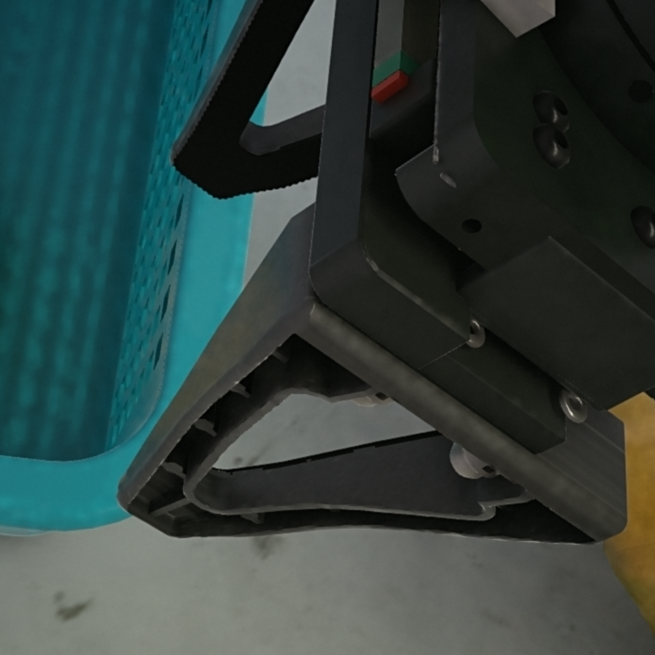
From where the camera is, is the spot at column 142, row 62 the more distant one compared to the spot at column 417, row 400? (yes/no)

Yes

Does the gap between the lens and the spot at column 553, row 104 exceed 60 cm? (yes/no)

No

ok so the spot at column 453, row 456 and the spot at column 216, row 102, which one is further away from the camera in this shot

The spot at column 216, row 102

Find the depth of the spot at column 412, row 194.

Around 23.6 cm

